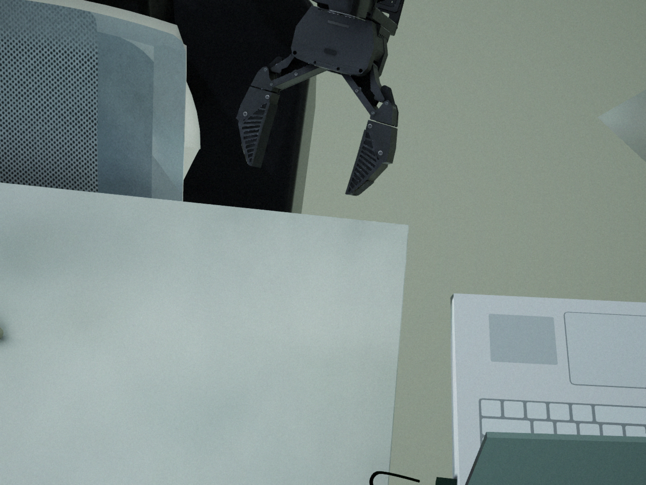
Along the camera's viewing axis, the surface at <311, 396> is 4.7 feet out.
Weighing the surface at <118, 445> against the surface at <251, 75> for camera distance, the nearer is the surface at <118, 445>.
The surface at <47, 452> appears at a camera distance of 4.5 feet.
Along the camera's viewing axis, the surface at <163, 225> is 5.1 feet out.
The camera is separated from the surface at <47, 401> by 4.6 feet.
The distance between the lens and the surface at <277, 71> is 4.6 feet.
